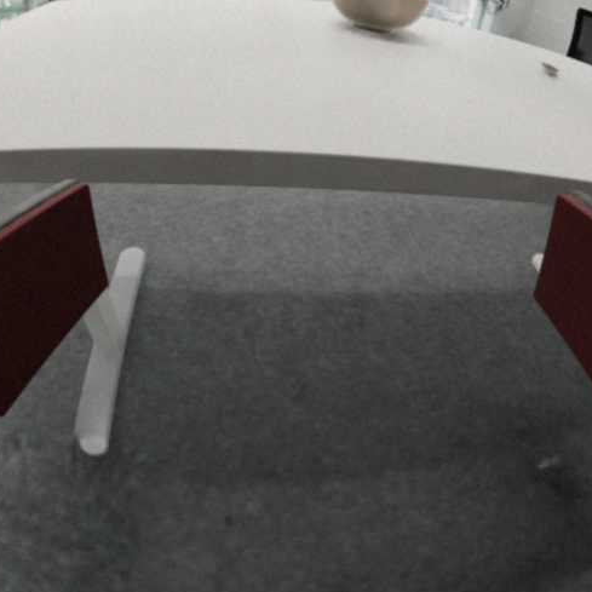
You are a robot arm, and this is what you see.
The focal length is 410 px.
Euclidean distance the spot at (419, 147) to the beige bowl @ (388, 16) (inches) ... 14
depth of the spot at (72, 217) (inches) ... 3
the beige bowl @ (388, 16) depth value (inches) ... 18
